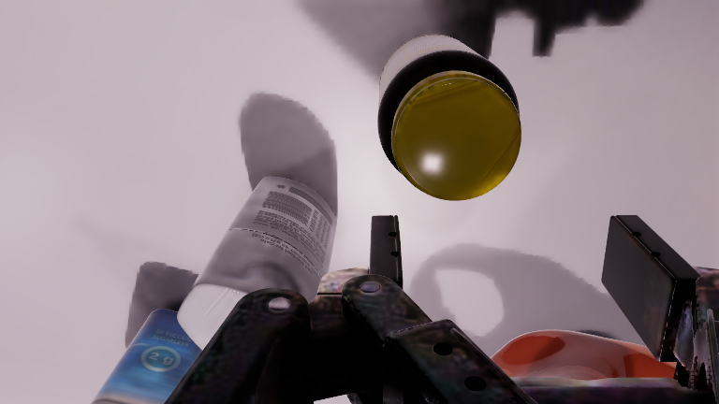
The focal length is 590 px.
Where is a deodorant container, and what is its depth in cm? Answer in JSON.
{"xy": [305, 223], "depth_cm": 26.2}
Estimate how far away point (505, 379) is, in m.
0.085
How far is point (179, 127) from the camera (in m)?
0.296
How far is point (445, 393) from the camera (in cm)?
8.4
